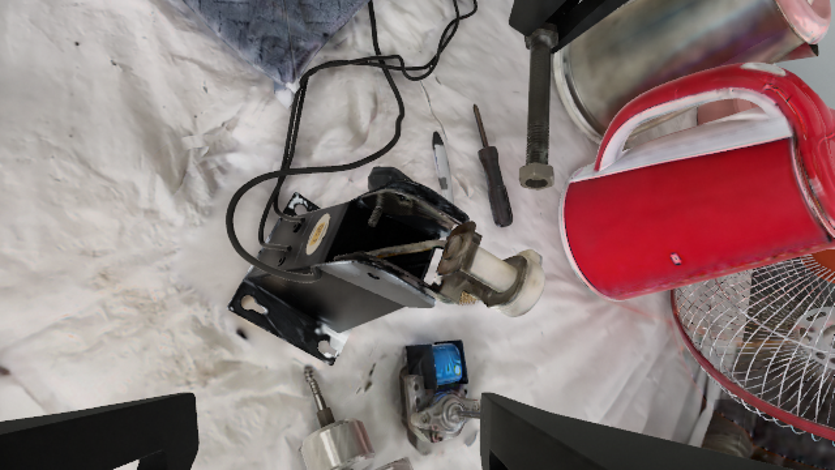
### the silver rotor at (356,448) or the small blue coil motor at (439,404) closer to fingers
silver rotor

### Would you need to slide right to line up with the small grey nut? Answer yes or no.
Yes

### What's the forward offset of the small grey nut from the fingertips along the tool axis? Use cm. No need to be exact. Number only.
7

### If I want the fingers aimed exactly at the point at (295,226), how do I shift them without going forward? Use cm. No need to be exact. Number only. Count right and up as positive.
[-7, +0]

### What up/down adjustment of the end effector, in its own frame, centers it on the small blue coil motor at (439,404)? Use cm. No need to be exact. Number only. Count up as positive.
-14

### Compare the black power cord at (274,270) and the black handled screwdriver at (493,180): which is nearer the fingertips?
black power cord

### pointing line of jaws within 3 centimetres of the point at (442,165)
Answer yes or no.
No

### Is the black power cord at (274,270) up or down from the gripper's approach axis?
down

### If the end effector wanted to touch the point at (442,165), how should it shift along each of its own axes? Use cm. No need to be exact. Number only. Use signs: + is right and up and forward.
[+4, +4, +40]

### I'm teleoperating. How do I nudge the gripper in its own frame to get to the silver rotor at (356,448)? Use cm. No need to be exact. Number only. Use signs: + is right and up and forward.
[-2, -14, +21]

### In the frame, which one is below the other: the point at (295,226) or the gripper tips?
The gripper tips

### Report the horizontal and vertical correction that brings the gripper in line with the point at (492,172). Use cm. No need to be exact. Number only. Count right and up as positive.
[+9, +3]

